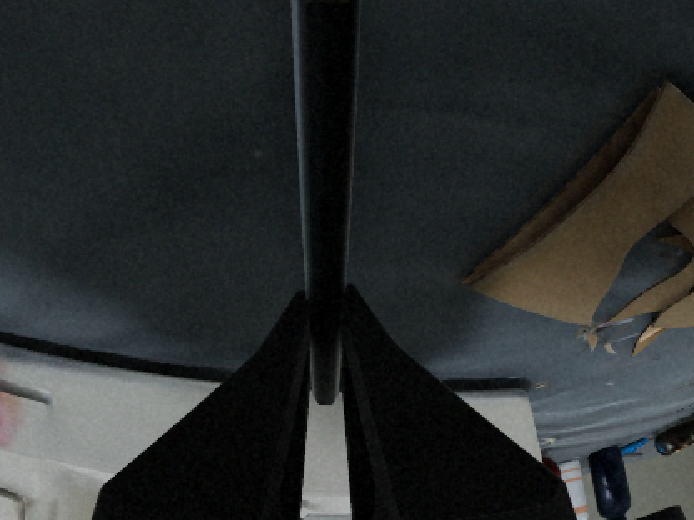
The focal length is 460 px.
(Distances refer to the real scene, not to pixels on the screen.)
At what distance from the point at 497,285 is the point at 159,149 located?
0.417 ft

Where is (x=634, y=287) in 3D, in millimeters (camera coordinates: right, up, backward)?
(138, -17, -194)

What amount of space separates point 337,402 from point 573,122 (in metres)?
0.17

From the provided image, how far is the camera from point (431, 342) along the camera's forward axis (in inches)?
8.58

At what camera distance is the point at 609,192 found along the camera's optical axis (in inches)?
4.99

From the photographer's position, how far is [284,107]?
0.11 metres

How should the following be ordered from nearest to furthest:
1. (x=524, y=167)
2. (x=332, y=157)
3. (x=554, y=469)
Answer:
(x=332, y=157) → (x=524, y=167) → (x=554, y=469)

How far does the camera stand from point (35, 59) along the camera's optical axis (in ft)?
0.30

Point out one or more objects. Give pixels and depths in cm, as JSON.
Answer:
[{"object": "large offcut", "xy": [673, 172], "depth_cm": 11.9}, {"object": "waisted offcut", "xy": [656, 299], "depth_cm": 20.2}, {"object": "dark pencil", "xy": [319, 62], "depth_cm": 5.5}]

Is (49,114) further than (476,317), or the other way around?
(476,317)

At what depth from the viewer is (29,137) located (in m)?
0.11

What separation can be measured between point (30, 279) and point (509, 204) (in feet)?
0.65

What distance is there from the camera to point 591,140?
123mm

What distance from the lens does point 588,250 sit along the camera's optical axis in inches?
5.80

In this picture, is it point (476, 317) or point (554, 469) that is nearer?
point (476, 317)

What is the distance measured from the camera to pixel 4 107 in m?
0.10

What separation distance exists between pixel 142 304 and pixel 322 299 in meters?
0.12

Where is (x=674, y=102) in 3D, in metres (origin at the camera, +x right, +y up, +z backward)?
(0.096, 0.042, -0.105)
